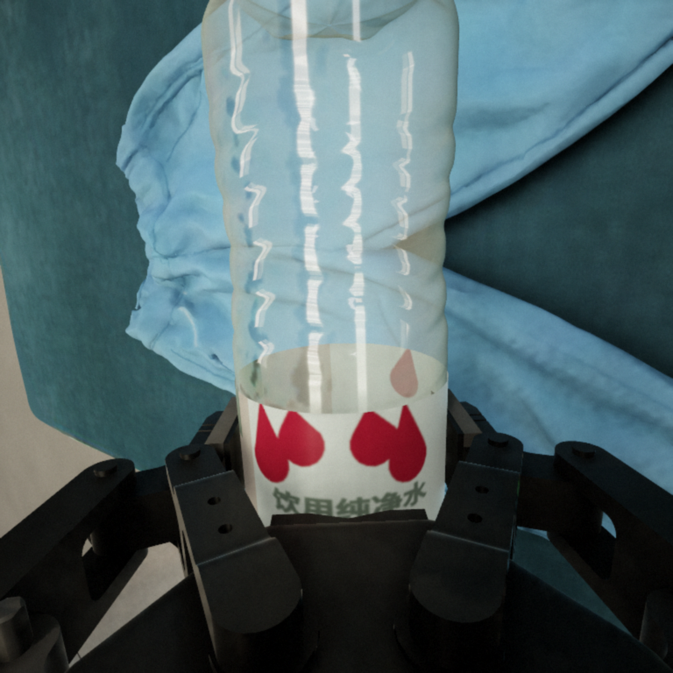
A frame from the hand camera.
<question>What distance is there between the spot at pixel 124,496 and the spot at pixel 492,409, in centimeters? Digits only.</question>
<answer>24.4</answer>
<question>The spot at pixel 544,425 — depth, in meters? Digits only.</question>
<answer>0.259</answer>
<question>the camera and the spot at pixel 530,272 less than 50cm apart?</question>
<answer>yes</answer>
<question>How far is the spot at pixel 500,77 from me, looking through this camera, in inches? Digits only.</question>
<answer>9.4</answer>
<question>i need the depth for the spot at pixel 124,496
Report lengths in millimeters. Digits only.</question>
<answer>100</answer>
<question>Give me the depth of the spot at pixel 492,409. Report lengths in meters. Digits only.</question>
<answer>0.289</answer>
